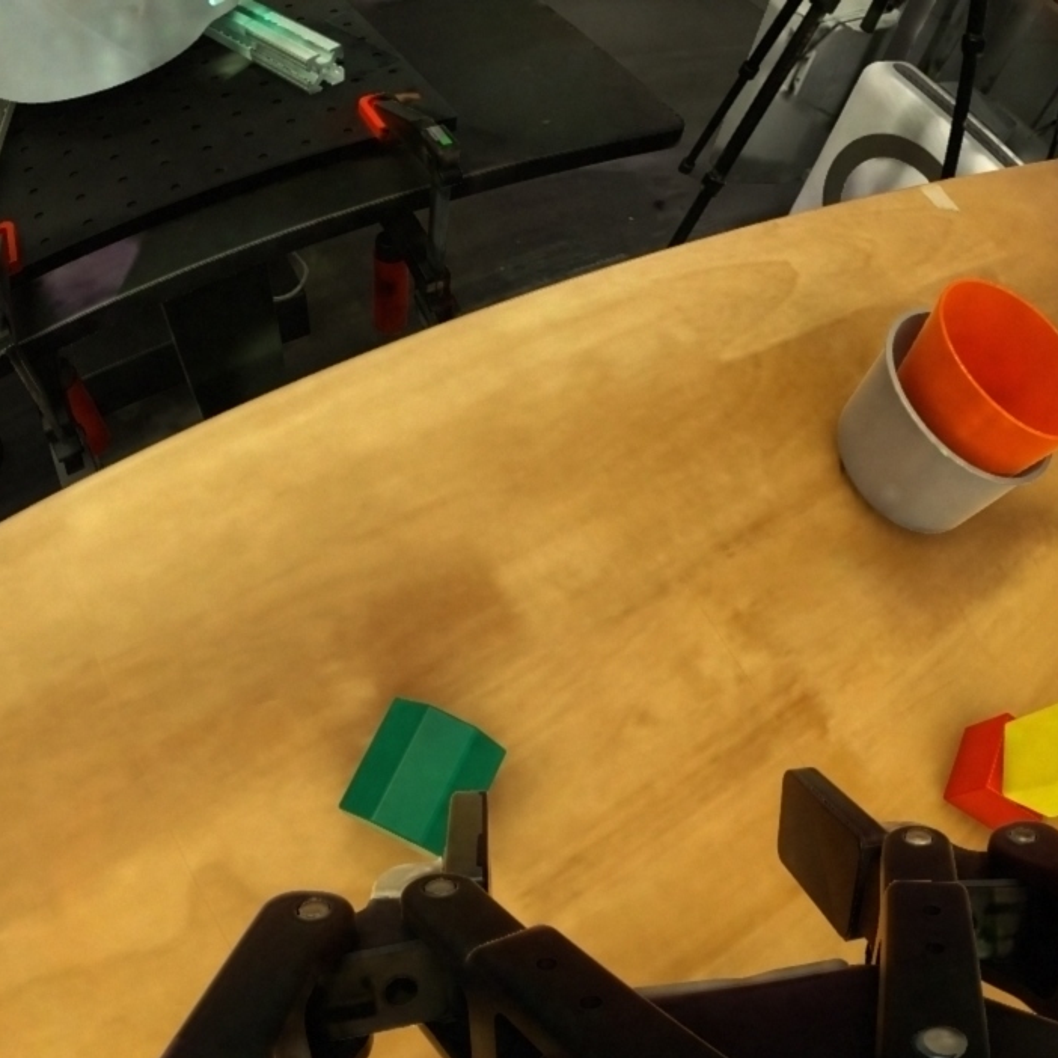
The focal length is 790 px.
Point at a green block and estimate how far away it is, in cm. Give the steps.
Location: (443, 743)
Endpoints: (391, 839), (455, 717)
Span in pixels = √((455 - 391)² + (839 - 717)²) = 138 px
Physical span ≈ 4.0 cm
Distance = focal length · physical span / span in pixels = 790 · 4.0 / 138 = 22.9 cm
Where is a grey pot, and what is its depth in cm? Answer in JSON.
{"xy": [900, 493], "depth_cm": 29.5}
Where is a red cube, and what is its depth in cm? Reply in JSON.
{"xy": [972, 791], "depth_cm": 25.2}
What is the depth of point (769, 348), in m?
0.34
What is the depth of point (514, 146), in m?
0.41
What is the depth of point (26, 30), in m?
0.29
